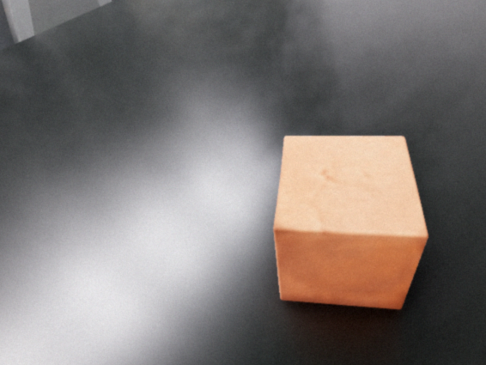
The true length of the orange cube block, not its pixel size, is 4.8 centimeters.
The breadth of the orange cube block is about 3.4 centimeters.
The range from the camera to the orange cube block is 9.1 centimeters.
